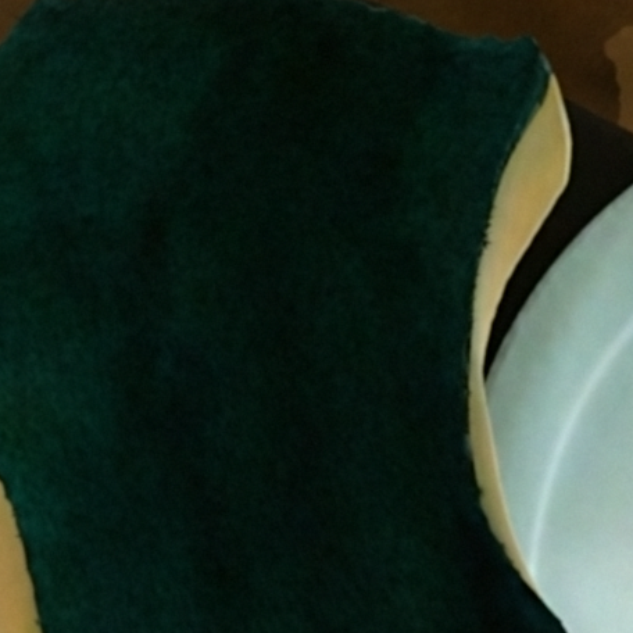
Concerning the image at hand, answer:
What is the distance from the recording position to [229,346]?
11.3 cm

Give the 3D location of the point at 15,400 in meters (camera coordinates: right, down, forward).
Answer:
(-0.028, 0.008, 0.110)

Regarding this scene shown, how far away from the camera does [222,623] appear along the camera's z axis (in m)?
0.102

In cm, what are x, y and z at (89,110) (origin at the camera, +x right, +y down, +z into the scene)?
(-2.4, -2.2, 12.5)

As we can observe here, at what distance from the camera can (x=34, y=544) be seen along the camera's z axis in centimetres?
10.3

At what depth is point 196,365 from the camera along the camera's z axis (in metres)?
0.112

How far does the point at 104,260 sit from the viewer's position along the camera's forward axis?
11.7 centimetres

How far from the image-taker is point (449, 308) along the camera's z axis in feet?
0.375

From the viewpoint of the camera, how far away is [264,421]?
0.110 meters

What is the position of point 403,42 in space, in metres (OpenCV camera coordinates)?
(0.009, -0.030, 0.128)

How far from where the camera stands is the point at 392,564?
104 millimetres

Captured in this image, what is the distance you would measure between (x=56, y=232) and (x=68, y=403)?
19mm

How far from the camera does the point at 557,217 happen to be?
233 mm
